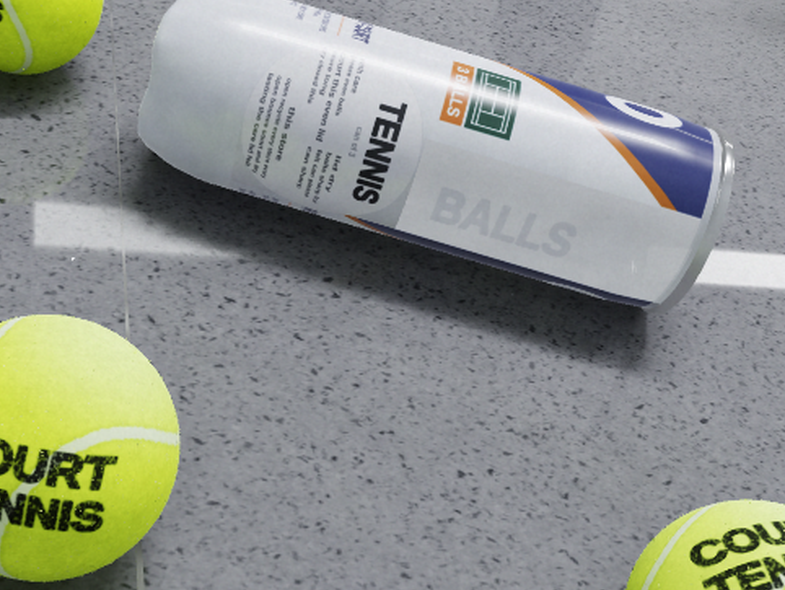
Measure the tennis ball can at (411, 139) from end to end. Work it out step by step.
Real span ≈ 20.9 cm
Opposite edges: (151, 62), (719, 230)
Span in pixels = √((719 − 151)² + (230 − 62)²) = 592 px
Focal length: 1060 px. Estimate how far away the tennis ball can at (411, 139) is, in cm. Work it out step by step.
Depth = focal length × real span / span in pixels = 1060 × 20.9 / 592 = 37.4 cm
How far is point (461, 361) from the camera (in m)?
0.38
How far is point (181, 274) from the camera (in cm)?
38.1
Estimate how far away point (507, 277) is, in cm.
42.3
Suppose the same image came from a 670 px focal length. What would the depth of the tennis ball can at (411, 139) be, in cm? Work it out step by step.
Depth = focal length × real span / span in pixels = 670 × 20.9 / 592 = 23.7 cm
